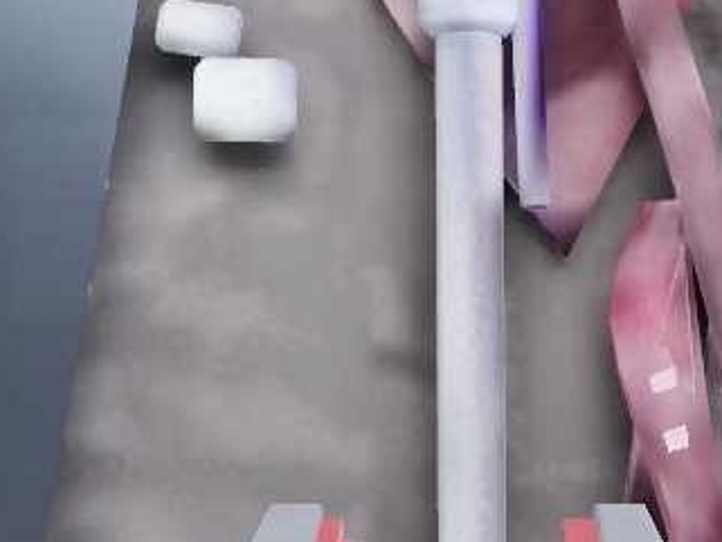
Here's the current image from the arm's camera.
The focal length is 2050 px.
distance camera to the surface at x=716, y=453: 8.6 inches
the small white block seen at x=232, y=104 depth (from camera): 8.6 inches
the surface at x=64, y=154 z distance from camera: 8.4 inches
